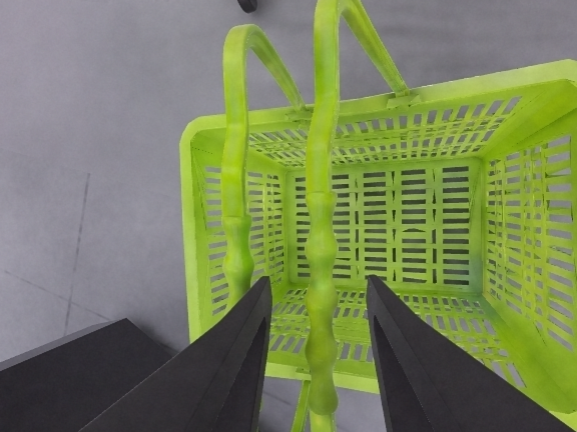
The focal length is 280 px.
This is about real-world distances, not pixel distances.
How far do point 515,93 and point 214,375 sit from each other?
10.14 inches

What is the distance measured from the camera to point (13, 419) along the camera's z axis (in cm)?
35.5

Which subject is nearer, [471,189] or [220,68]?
[471,189]

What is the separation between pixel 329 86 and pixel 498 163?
301 mm

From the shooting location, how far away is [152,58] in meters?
0.543

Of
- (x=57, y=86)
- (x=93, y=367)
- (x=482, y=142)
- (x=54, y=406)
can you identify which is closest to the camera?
(x=482, y=142)

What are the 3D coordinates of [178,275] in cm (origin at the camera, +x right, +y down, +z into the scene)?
(-19.5, 10.8, 54.5)

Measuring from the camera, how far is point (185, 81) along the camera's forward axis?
1.699 ft

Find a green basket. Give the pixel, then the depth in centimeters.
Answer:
(572, 90), 17.5 centimeters

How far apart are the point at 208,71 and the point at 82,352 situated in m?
0.482

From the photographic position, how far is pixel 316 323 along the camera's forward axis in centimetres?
10.1

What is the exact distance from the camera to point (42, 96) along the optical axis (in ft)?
2.164

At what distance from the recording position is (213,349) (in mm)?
66

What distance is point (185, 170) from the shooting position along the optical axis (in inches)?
11.72

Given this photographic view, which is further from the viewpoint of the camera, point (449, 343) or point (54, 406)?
point (54, 406)

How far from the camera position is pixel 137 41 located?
21.82 inches

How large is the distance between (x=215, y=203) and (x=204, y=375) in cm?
46.3

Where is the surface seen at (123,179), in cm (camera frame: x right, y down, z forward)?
(-31.2, -7.2, 58.4)
